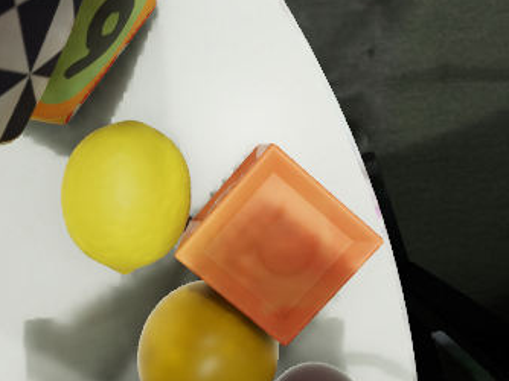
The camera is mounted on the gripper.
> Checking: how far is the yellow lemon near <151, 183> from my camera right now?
Roughly 13.1 cm.
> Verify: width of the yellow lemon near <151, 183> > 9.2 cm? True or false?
false
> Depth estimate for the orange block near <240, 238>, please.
It's about 13.3 cm away.
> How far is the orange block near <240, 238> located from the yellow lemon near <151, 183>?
Around 3.7 cm.
